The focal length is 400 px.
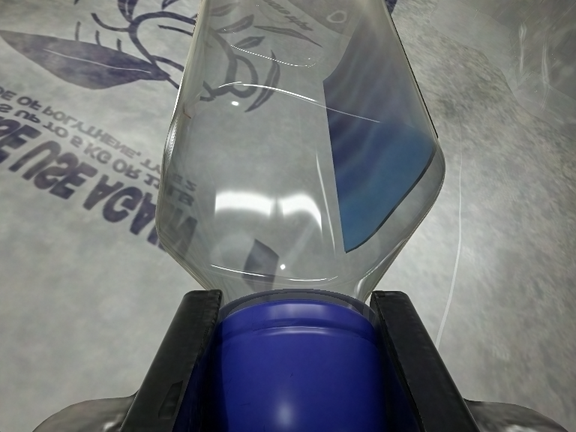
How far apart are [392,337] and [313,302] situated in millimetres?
13

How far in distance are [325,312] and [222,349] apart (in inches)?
0.69

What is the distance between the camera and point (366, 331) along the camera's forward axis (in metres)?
0.067

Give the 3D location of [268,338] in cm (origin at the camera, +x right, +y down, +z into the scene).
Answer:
(-0.3, 1.9, 6.1)

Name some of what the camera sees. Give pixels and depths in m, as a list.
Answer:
- clear bottle [301,172]: 0.071 m

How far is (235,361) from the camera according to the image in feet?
0.202

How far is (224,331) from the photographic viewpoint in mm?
67

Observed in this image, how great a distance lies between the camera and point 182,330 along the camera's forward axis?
63 millimetres

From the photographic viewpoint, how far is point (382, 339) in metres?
0.065

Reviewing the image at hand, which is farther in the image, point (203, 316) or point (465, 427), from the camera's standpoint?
point (203, 316)

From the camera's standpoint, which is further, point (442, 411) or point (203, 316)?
point (203, 316)

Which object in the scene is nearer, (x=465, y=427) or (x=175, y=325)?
(x=465, y=427)

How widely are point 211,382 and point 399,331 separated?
0.101ft

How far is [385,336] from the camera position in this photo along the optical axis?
0.206ft

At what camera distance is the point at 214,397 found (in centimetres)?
6.2

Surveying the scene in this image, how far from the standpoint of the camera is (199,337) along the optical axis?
6.1 cm

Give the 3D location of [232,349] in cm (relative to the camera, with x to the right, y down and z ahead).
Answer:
(-0.9, 2.1, 6.3)
